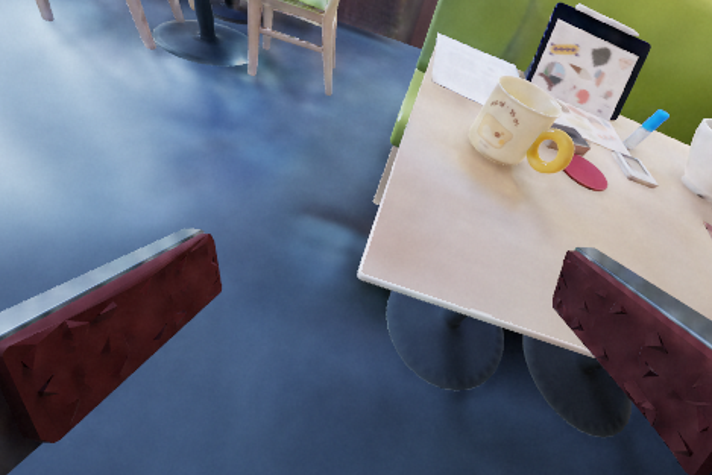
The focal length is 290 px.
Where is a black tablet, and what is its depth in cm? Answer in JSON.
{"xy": [608, 35], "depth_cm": 65.5}
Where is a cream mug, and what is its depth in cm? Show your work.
Location: (516, 138)
Edge pixels: (482, 105), (573, 156)
Apparent size = sqrt((573 - 482)^2 + (156 - 105)^2) = 104 px
Real size: about 13.7 cm
Depth = focal length * real size / apparent size = 290 * 13.7 / 104 = 38.2 cm
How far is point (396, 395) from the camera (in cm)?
87.7
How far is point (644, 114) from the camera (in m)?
1.24
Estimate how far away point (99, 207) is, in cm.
94.4
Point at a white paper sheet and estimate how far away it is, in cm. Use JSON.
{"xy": [459, 75], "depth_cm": 58.4}
